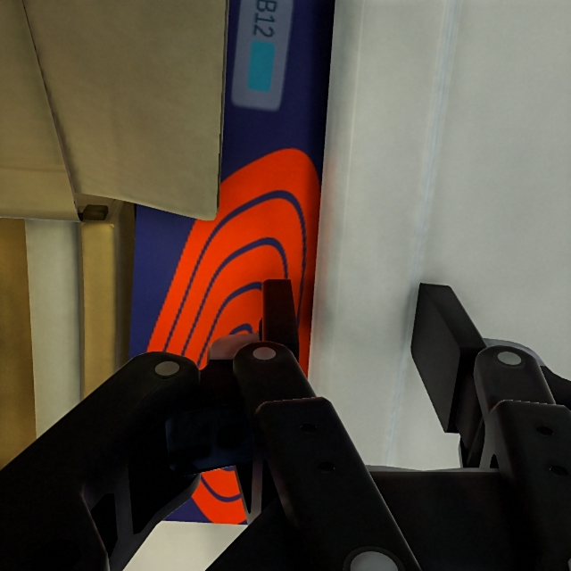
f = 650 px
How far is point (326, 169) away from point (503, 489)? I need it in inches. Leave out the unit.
3.5
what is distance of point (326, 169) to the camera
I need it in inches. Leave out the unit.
6.2
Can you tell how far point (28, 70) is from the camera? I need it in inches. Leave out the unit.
4.9
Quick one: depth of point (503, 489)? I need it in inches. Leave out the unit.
3.8
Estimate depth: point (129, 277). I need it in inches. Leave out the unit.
7.8
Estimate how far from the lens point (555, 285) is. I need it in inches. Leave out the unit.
6.9
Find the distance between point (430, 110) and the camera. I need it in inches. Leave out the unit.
5.8
